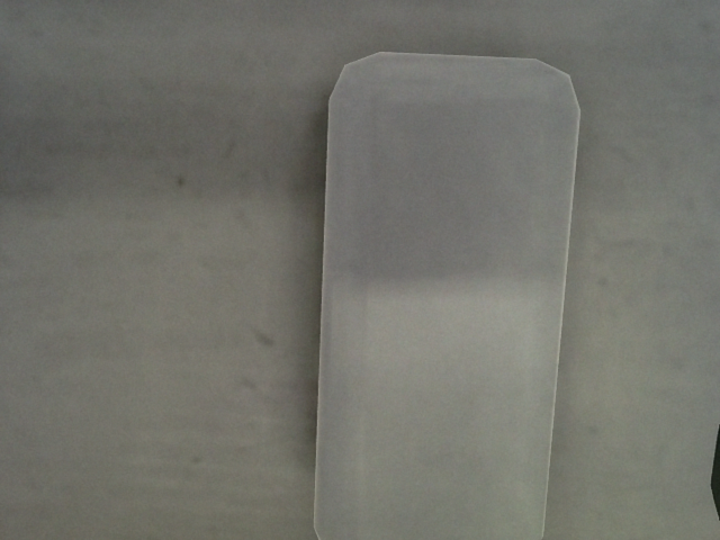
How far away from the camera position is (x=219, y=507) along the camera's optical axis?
0.171 m

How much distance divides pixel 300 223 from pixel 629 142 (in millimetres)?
65

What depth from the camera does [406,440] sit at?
134mm

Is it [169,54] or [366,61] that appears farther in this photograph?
[169,54]

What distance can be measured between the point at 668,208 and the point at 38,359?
0.127m

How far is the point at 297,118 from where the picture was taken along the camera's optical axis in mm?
158

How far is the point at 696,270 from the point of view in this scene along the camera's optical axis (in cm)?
16.3

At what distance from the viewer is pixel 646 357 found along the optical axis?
16.6 centimetres

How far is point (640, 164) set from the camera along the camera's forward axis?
0.159 meters

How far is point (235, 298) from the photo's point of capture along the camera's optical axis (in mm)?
164

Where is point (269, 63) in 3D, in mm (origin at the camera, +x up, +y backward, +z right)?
(39, -156, -17)

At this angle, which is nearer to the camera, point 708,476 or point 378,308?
point 378,308

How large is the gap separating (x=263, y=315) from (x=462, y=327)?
4.8cm

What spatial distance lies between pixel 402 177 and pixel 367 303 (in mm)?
20

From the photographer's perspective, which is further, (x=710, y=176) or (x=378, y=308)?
(x=710, y=176)

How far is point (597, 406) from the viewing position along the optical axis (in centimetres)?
16.8

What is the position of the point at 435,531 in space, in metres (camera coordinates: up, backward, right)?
(-0.043, -0.137, 0.012)

